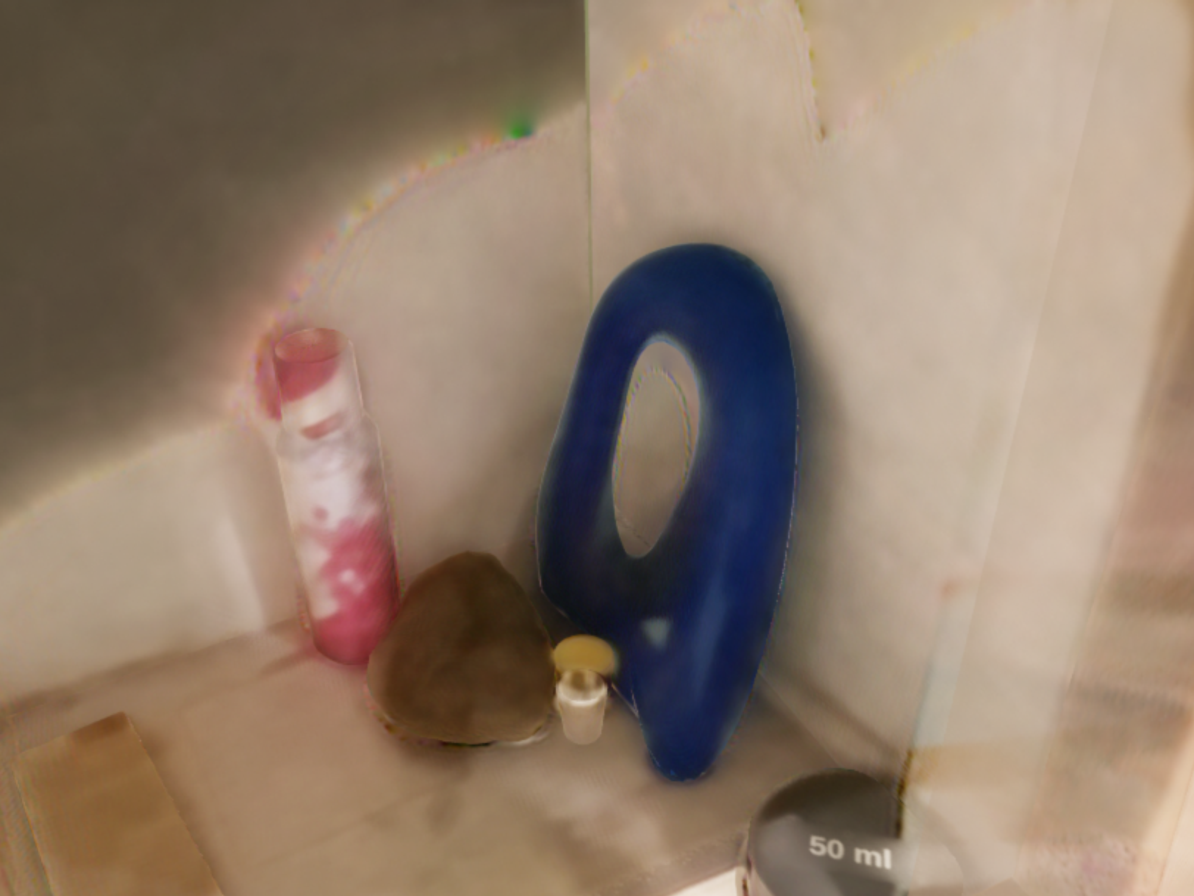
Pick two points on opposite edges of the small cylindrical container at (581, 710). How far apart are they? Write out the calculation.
True span ≈ 3.1 cm
Edge pixels: (581, 667), (581, 744)
Span in pixels = 744 − 667 = 77 px
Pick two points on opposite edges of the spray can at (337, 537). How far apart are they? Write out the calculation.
True span ≈ 4.3 cm
Edge pixels: (294, 546), (392, 527)
Span in pixels = √((392 − 294)² + (546 − 527)²) = 100 px
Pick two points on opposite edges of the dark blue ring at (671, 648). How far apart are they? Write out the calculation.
True span ≈ 19.8 cm
Edge pixels: (632, 711), (706, 242)
Span in pixels = √((706 − 632)² + (711 − 242)²) = 475 px
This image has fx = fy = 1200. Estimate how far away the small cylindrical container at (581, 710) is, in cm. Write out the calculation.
Distance = focal length × true span / span in pixels = 1200 × 3.1 / 77 = 48.3 cm
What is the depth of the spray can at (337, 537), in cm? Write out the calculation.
Distance = focal length × true span / span in pixels = 1200 × 4.3 / 100 = 51.6 cm
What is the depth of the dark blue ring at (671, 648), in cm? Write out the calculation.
Distance = focal length × true span / span in pixels = 1200 × 19.8 / 475 = 50.0 cm
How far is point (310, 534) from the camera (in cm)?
50.7
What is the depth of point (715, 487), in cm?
45.1
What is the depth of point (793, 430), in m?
0.42
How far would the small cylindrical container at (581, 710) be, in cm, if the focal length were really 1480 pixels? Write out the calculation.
Distance = focal length × true span / span in pixels = 1480 × 3.1 / 77 = 59.6 cm
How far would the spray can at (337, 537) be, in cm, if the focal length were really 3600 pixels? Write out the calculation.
Distance = focal length × true span / span in pixels = 3600 × 4.3 / 100 = 154.8 cm
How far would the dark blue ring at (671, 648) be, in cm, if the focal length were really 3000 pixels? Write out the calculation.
Distance = focal length × true span / span in pixels = 3000 × 19.8 / 475 = 125.1 cm
